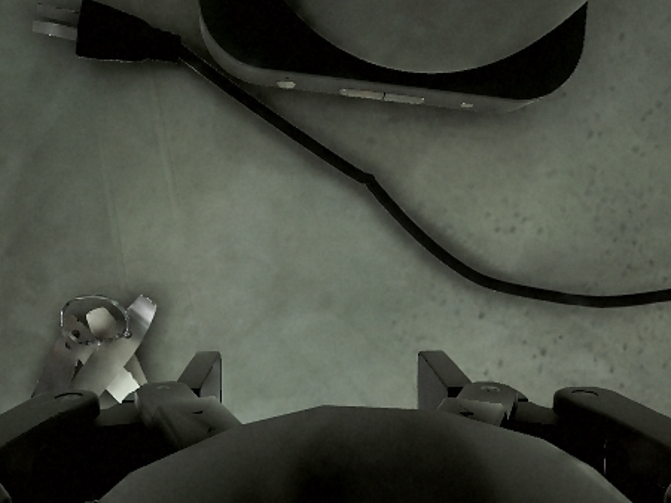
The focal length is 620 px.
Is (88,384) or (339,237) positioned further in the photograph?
(339,237)

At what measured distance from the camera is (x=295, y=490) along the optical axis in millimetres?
40

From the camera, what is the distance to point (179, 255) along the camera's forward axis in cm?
29.6

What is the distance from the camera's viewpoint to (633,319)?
339 millimetres

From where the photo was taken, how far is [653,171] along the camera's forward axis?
33.9 centimetres

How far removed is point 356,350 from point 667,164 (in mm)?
192

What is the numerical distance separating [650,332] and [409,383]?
0.438 ft

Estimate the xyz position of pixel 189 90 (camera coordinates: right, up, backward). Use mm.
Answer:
(-70, 77, -295)

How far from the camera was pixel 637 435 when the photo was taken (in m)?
0.114

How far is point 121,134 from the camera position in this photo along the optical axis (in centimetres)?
29.0

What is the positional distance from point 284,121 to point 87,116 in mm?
93

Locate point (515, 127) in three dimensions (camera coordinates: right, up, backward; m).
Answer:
(0.092, 0.064, -0.325)

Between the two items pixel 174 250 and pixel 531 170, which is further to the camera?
pixel 531 170

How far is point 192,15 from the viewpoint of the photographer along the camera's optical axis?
0.966ft

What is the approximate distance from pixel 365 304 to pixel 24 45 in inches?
7.99

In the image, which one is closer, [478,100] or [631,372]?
[478,100]

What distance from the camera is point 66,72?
0.285m
